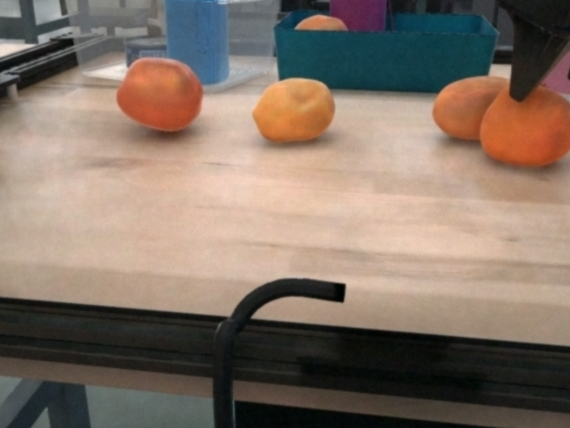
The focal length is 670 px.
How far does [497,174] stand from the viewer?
516 millimetres

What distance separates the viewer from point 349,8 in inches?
32.51

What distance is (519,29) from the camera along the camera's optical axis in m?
0.46

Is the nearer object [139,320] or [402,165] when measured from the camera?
[139,320]

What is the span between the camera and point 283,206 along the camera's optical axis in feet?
1.50

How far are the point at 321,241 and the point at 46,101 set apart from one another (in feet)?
1.45

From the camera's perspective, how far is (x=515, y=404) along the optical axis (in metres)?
0.28

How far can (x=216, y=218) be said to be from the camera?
43.7 cm

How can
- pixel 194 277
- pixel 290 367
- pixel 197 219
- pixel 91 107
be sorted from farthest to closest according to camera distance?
pixel 91 107
pixel 197 219
pixel 194 277
pixel 290 367

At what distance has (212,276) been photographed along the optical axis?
1.195ft

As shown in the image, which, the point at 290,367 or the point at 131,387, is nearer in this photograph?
the point at 290,367

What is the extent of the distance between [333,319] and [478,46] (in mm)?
498

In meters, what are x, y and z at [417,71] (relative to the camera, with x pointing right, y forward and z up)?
(0.147, 0.749, 0.159)

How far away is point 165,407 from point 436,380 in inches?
52.75

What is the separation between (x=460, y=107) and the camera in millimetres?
569

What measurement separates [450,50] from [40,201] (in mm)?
472

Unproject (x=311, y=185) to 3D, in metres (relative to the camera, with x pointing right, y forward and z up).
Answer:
(0.020, 0.494, 0.021)
